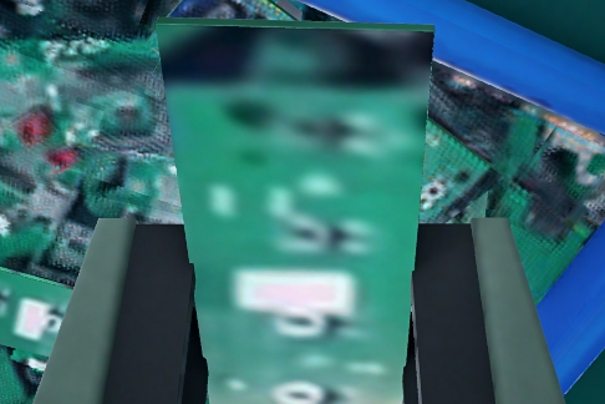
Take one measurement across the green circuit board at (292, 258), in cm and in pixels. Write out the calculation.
Physical size ≈ 2.6 cm
Edges: (188, 256), (414, 262)
Size in the image = √((414 - 188)² + (262 - 256)²) = 226 px
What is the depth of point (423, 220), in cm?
25.5
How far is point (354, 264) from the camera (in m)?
0.12
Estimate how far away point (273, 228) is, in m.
0.12
